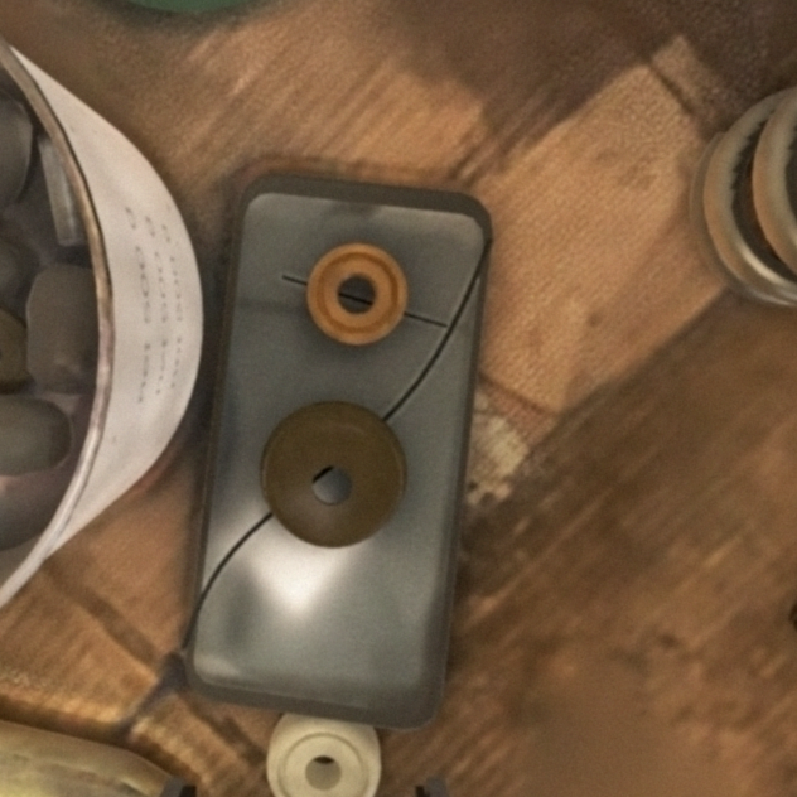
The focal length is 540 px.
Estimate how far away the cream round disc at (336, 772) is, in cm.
16.9
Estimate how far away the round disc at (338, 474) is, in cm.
15.3
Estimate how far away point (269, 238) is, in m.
0.16
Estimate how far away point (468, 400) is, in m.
0.16
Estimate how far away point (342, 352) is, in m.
0.16
